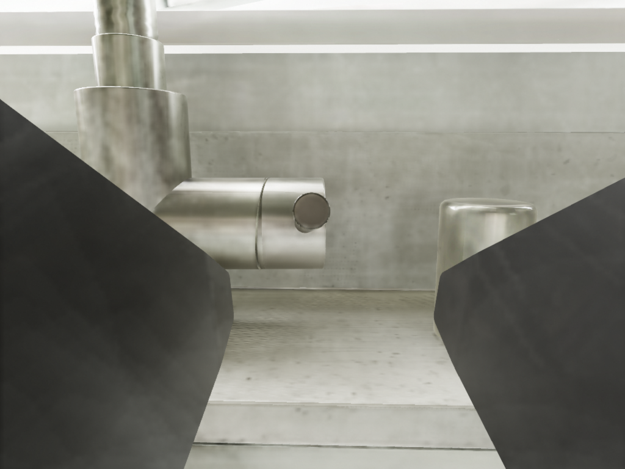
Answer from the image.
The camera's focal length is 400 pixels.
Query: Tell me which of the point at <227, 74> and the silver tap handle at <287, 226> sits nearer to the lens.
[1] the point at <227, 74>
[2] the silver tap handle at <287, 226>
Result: [2]
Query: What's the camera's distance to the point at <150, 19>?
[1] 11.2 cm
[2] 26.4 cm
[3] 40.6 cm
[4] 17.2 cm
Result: [4]
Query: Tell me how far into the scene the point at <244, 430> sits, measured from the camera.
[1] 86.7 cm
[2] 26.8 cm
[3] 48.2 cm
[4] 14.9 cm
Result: [4]
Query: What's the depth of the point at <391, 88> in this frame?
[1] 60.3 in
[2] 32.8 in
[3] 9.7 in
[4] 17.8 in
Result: [3]
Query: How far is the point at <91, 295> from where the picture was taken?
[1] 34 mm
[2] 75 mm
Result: [1]
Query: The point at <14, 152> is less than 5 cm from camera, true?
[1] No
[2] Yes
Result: [2]
